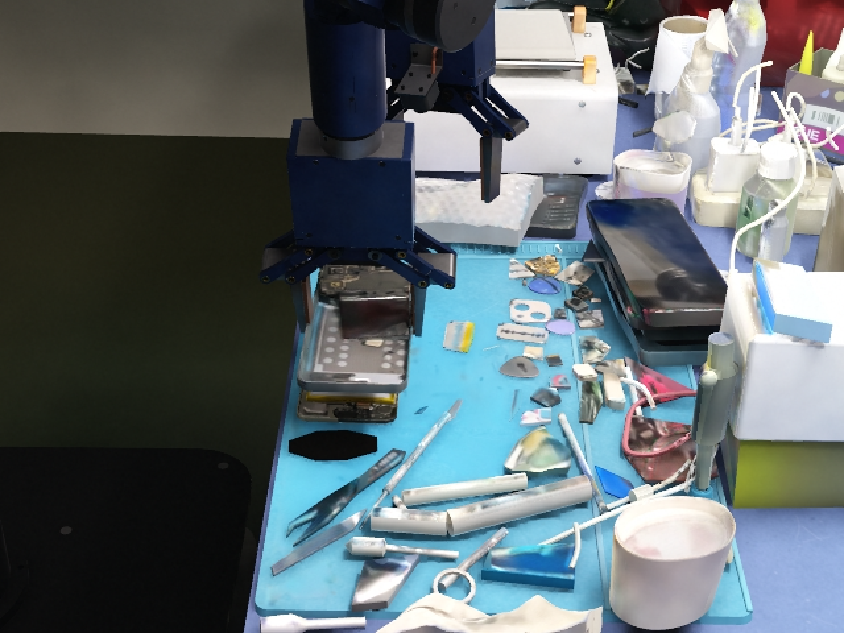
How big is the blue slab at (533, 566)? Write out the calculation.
Actual size ~ 5.5 cm
Edges: (482, 566), (568, 566)
Size in the image = 568 - 482 = 86 px
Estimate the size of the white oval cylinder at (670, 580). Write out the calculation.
Actual size ~ 8.3 cm
Edges: (667, 628), (677, 496)
Size in the image = sqrt((677 - 667)**2 + (628 - 496)**2) = 132 px
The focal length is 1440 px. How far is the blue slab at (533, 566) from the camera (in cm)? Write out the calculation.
Distance = focal length * actual size / size in the image = 1440 * 5.5 / 86 = 92.1 cm
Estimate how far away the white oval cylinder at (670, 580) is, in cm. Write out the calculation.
Distance = focal length * actual size / size in the image = 1440 * 8.3 / 132 = 90.5 cm
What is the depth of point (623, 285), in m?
1.147
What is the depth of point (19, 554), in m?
1.479
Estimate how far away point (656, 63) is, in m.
1.493
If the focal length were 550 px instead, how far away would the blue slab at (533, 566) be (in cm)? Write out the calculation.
Distance = focal length * actual size / size in the image = 550 * 5.5 / 86 = 35.2 cm
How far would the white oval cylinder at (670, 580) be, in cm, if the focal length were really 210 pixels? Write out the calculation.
Distance = focal length * actual size / size in the image = 210 * 8.3 / 132 = 13.2 cm
